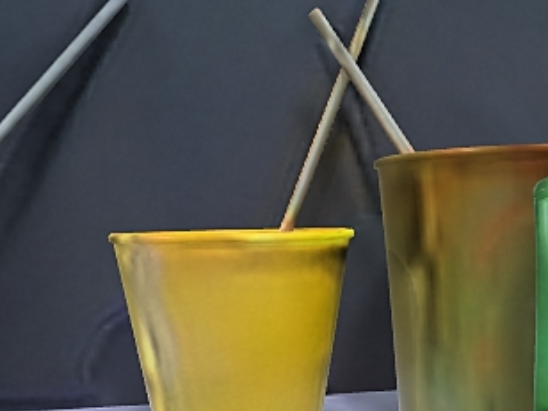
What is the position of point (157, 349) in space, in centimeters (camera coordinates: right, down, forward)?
(-2.9, 3.6, 18.8)

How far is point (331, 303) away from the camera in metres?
0.193

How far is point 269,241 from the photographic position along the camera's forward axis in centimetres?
17.5

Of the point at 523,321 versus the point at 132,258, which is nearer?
the point at 523,321

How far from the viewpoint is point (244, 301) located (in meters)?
0.178

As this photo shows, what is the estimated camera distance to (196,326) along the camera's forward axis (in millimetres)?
180

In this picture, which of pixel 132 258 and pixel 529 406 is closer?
pixel 529 406

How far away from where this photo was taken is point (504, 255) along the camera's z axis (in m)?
0.167

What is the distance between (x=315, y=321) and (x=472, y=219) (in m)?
0.049

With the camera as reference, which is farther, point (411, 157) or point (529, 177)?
point (411, 157)

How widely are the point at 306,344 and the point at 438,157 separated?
5.9cm

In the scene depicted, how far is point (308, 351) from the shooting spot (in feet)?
0.613

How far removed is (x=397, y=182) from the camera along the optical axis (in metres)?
0.193

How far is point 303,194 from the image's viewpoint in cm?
23.4

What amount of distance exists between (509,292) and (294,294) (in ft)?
0.177

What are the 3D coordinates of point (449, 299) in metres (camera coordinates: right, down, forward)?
(0.045, 0.024, 0.178)

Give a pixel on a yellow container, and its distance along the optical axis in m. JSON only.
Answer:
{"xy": [251, 342], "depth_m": 0.179}
